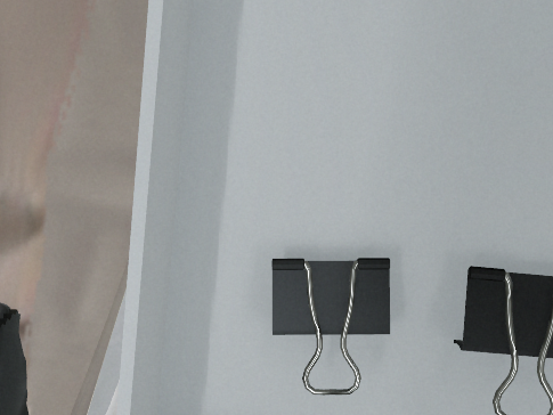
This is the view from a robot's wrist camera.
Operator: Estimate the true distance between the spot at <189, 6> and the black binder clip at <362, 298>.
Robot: roughly 0.053 metres
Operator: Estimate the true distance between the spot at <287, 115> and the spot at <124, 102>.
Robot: roughly 0.136 metres
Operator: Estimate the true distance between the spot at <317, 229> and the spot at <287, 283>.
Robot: roughly 0.011 metres
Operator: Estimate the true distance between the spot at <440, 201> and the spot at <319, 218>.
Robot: roughly 0.020 metres
